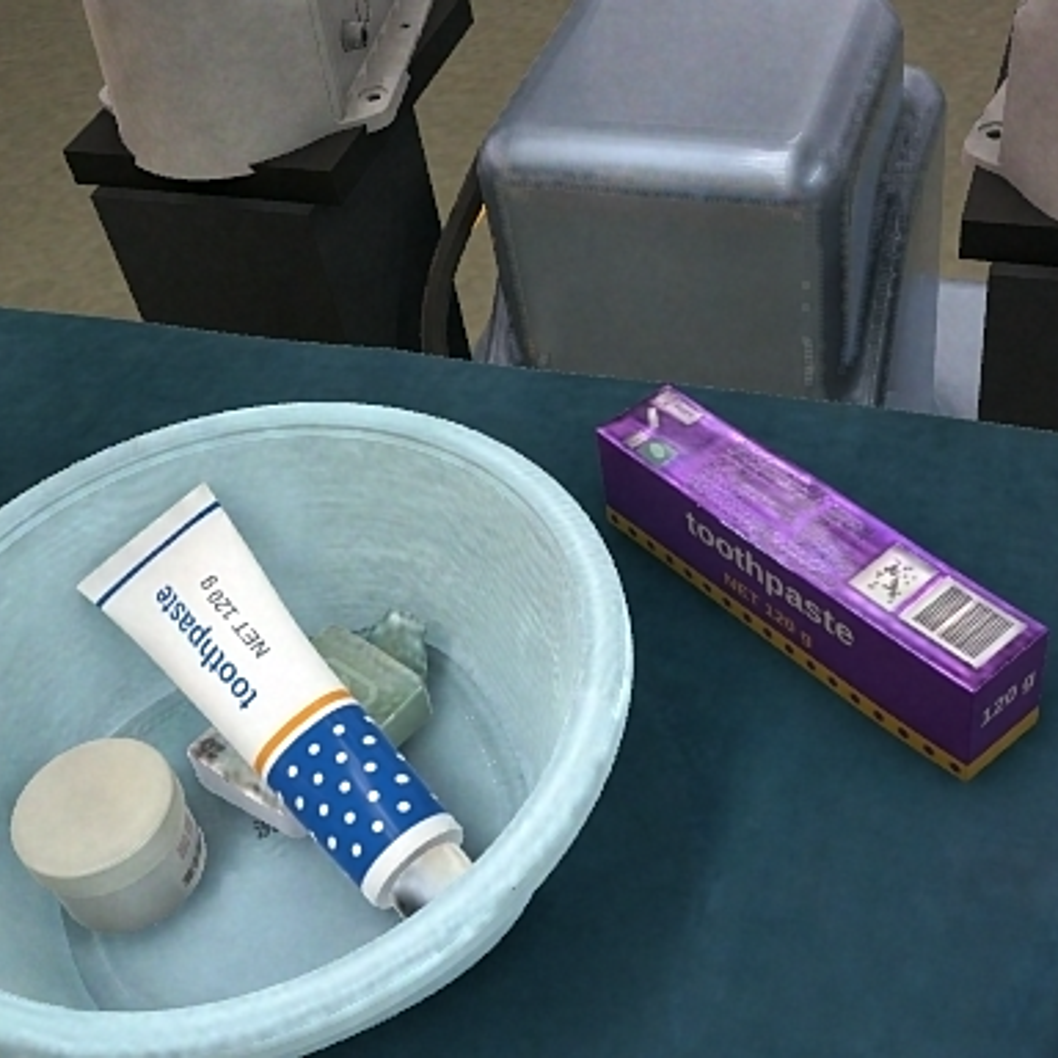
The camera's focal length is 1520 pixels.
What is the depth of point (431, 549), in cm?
56.8
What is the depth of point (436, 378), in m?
0.705
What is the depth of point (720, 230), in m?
0.799
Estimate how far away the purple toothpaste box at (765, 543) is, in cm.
56.3
